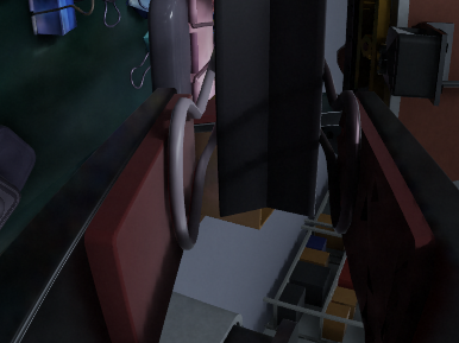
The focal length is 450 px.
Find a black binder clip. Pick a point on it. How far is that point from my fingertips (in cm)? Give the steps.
Where the fingertips would meet: pixel (264, 150), depth ≈ 8.0 cm
Black binder clip: pixel (253, 31), depth ≈ 8.7 cm
Forward = object depth - fingertip depth = 8.7 - 8.0 = 0.7 cm
Right of the fingertips ≈ -0.2 cm
Down from the fingertips ≈ -2.3 cm
Total distance = √(forward² + right² + down²) = √(0.7² + (-0.2)² + (-2.3)²) = 2.4 cm
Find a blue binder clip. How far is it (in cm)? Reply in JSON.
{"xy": [52, 20], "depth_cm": 27.8}
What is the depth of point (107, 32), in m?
0.37
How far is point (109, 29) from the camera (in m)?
0.37
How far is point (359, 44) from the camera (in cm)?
19.7
